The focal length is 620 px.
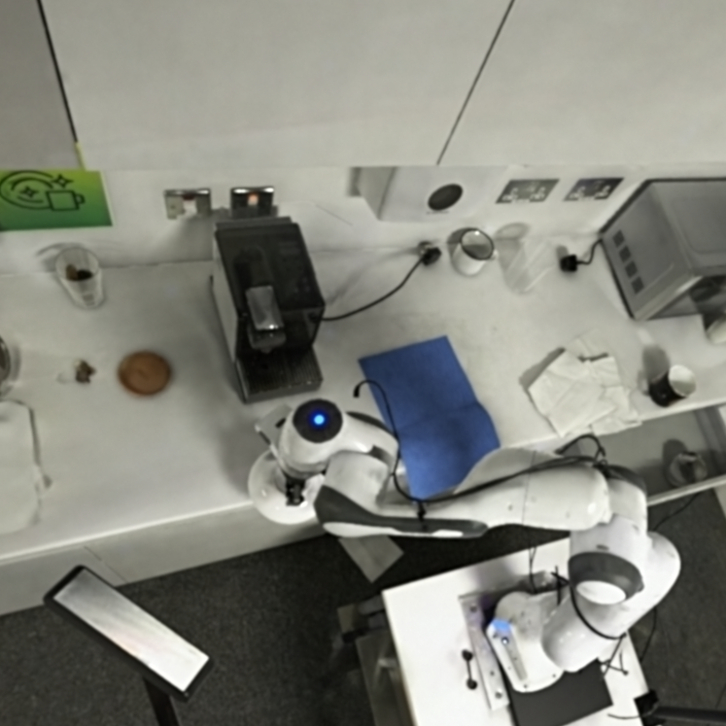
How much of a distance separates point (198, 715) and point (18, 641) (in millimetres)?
565

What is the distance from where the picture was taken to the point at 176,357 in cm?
138.2

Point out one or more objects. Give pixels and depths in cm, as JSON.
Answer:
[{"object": "black coffee machine", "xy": [287, 291], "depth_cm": 122.9}, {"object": "microwave", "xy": [680, 251], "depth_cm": 152.2}]

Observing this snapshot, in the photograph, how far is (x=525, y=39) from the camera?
0.74 m

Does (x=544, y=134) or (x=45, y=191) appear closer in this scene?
(x=544, y=134)

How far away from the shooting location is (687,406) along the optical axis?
1.64m

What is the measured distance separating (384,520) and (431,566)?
144.5 centimetres

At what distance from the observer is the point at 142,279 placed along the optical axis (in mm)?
1444

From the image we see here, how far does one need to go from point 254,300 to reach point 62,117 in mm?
520

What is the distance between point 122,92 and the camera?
69.2cm

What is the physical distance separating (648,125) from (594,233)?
0.93 meters

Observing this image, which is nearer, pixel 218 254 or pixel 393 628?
pixel 218 254

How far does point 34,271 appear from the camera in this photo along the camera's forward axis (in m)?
1.39

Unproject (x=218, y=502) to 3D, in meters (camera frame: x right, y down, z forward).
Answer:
(-0.285, 0.290, 1.267)

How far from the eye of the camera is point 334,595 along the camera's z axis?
2079 millimetres

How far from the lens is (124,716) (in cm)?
181.4

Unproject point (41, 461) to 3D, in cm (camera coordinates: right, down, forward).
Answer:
(-60.2, 19.8, 123.4)

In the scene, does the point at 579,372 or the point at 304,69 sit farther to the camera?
the point at 579,372
